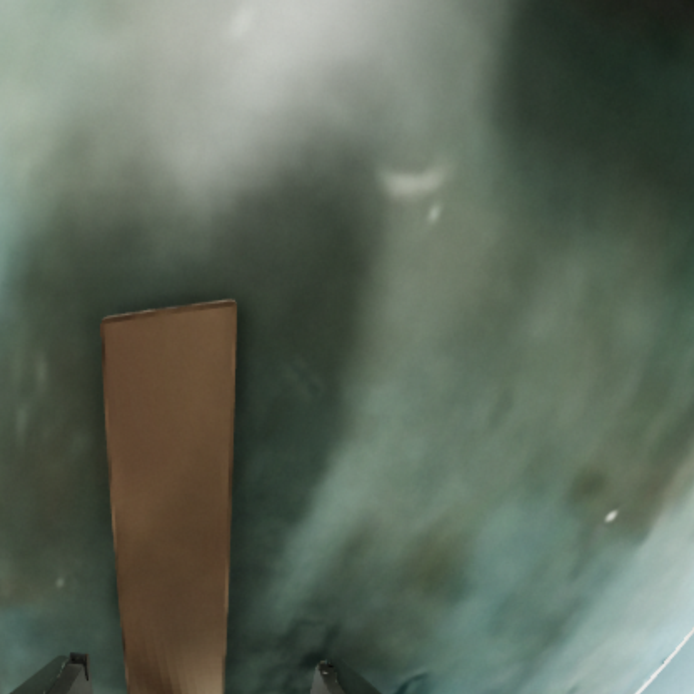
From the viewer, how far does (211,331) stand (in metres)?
0.079

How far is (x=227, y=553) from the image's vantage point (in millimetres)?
88

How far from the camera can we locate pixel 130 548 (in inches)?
3.32

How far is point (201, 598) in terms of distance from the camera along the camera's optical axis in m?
0.089

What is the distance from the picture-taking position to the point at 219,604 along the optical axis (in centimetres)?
9.0

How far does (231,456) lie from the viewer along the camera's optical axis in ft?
0.276

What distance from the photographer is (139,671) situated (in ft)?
0.297

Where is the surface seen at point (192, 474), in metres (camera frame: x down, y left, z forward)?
(0.018, 0.022, 0.083)

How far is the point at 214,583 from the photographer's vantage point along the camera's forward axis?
8.9 cm
